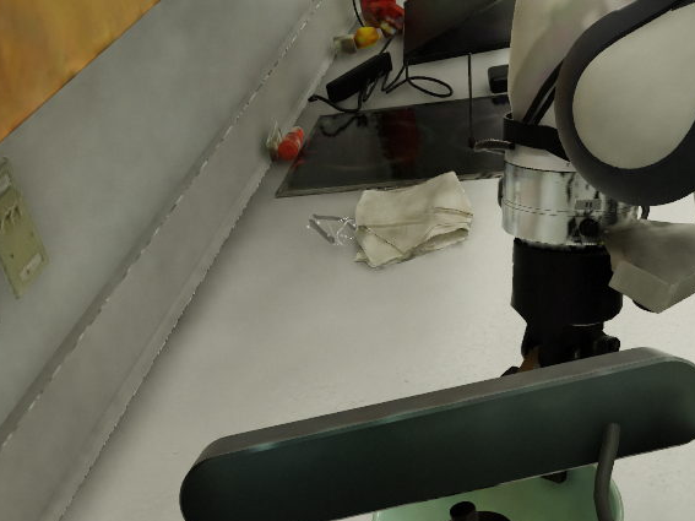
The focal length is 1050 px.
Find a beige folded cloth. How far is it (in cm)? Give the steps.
Pixel: (428, 217)
Opposite edges: (355, 232), (471, 207)
Size in pixels = √((471 - 355)² + (232 - 207)²) = 119 px
Physical size ≈ 15.1 cm
Depth = focal length × physical size / size in pixels = 1050 × 15.1 / 119 = 133.2 cm
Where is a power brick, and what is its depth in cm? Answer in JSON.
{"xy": [381, 68], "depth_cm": 184.5}
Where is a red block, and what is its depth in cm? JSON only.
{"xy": [386, 20], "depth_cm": 200.4}
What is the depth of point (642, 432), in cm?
32.7
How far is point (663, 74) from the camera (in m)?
0.504
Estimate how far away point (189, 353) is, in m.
1.185
